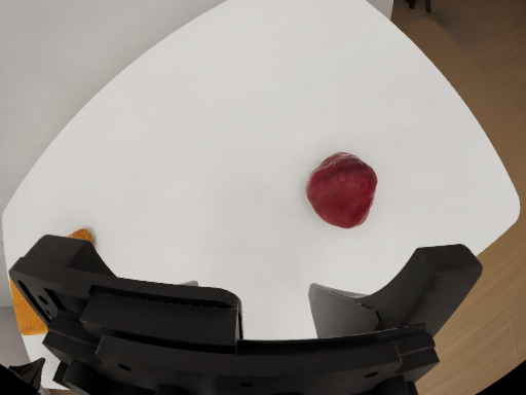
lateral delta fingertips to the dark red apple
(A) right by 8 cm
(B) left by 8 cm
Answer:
A
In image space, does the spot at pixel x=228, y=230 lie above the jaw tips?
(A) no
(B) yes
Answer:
B
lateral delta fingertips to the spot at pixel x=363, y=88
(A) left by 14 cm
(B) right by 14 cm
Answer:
B
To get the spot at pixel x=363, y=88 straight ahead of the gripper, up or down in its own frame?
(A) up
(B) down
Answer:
A
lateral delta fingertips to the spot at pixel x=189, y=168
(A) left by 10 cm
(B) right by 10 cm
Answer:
A
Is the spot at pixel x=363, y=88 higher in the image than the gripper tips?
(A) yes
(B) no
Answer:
A
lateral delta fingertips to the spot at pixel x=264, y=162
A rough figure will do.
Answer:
Right by 1 cm
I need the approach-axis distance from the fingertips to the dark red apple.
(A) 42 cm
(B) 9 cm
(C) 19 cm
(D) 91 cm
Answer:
B
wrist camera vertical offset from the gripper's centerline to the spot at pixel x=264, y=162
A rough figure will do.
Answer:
Up by 1 cm
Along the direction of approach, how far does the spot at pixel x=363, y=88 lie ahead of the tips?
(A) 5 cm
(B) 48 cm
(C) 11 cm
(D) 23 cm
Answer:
D
